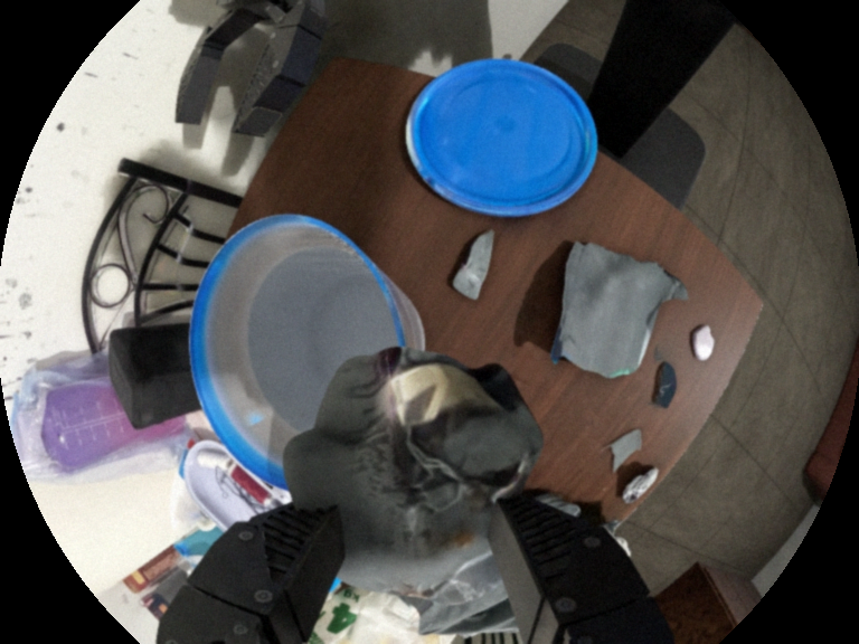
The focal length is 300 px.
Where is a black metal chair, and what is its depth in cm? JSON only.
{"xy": [153, 173], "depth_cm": 20.6}
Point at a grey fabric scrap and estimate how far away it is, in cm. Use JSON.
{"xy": [592, 316], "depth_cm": 22.9}
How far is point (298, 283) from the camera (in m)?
0.26
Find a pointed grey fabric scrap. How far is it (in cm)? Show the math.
Pixel: (475, 255)
Opposite edges: (463, 294), (487, 230)
Size in pixels = √((487 - 463)² + (294 - 230)²) = 68 px
Actual size ≈ 6.2 cm
Depth = focal length × actual size / size in pixels = 300 × 6.2 / 68 = 27.4 cm
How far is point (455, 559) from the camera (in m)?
0.10
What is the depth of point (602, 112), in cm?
46.8
